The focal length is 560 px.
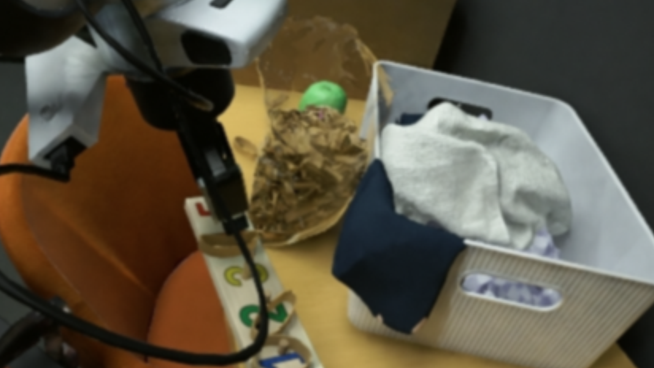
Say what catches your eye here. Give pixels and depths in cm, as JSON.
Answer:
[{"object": "brown ring", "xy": [302, 349], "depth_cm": 42.0}]

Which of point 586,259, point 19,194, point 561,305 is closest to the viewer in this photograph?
point 561,305

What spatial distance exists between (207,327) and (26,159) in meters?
0.411

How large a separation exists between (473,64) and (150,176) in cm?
62.8

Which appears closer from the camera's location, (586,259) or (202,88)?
(202,88)

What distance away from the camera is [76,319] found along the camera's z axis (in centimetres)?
19.1

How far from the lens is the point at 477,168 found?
61.3 cm

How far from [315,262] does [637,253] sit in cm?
34.6

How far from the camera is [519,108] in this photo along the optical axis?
85.4cm

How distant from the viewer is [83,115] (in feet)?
1.060

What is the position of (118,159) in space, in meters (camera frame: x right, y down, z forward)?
(-0.353, -0.042, 0.917)

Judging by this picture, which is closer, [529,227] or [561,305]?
[561,305]

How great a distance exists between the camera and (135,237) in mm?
961

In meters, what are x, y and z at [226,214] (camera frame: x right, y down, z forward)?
(-0.051, 0.016, 0.277)

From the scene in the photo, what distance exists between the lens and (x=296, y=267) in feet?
2.213

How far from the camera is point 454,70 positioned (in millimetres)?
1112

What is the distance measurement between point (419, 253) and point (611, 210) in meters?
0.295

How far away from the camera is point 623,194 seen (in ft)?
2.171
